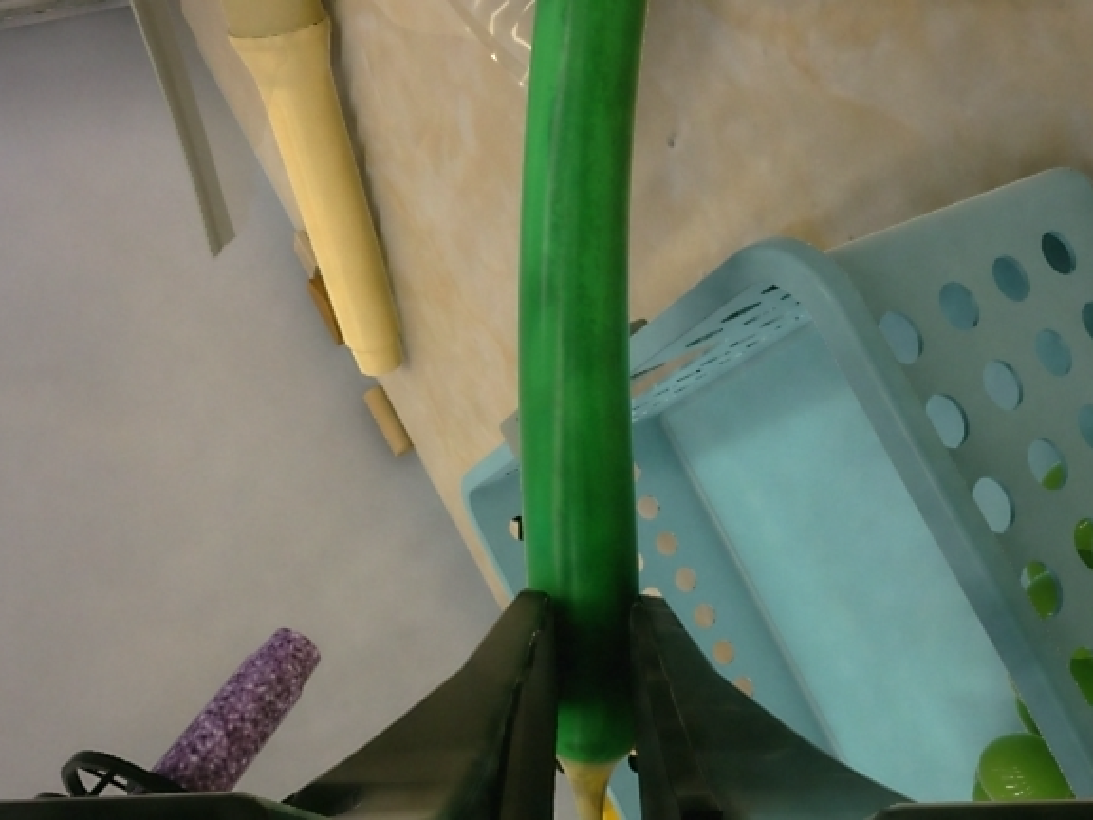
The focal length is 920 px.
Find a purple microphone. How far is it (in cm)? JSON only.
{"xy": [221, 729], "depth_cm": 44.6}
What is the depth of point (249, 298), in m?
0.669
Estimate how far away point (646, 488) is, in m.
0.344
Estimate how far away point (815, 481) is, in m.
0.293
